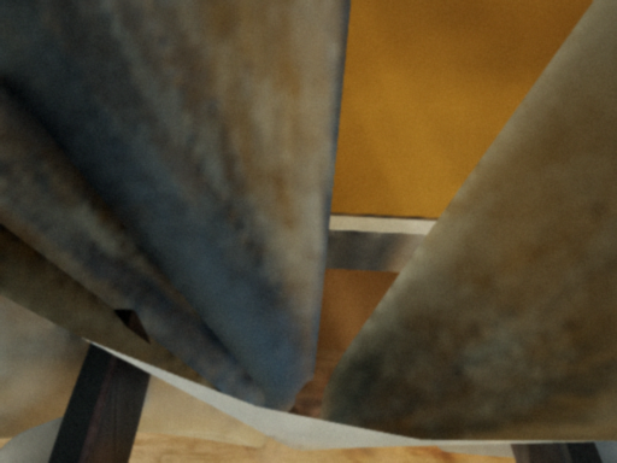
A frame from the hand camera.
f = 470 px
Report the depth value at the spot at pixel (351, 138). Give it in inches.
roughly 23.3 inches
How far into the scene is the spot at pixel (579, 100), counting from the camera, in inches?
roughly 3.4 inches
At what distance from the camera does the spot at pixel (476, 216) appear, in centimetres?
roughly 13.5 centimetres
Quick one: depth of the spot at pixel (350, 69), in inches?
roughly 25.2 inches
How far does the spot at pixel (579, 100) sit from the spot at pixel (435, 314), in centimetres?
roughly 7.7 centimetres
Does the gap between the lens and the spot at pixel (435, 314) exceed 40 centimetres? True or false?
false
